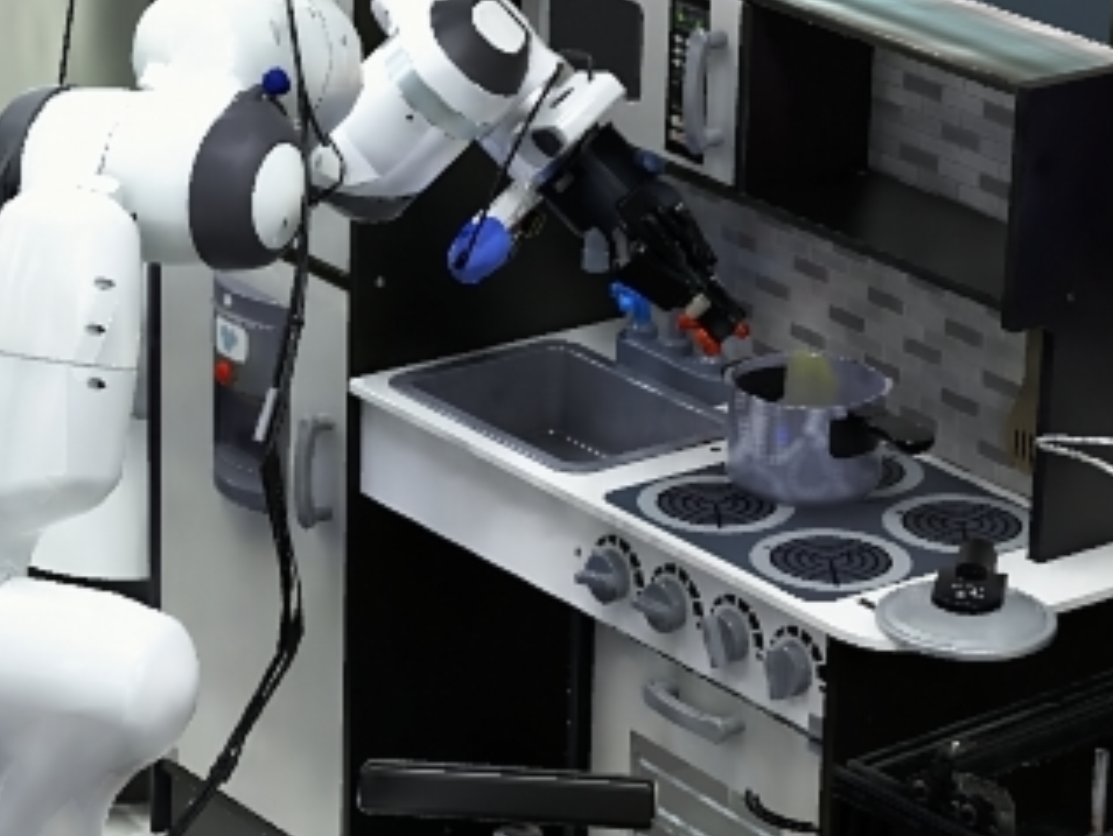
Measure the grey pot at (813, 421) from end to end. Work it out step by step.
Actual size: about 15.7 cm
Edges: (728, 430), (927, 430)
Size in pixels = 927 - 728 = 199 px
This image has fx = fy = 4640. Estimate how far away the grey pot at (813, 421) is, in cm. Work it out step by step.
Depth = focal length * actual size / size in pixels = 4640 * 15.7 / 199 = 366.1 cm
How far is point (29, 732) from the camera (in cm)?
287.3
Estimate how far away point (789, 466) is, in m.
3.467
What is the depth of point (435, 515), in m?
3.676
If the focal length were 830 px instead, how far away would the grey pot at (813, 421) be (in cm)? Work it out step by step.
Depth = focal length * actual size / size in pixels = 830 * 15.7 / 199 = 65.5 cm
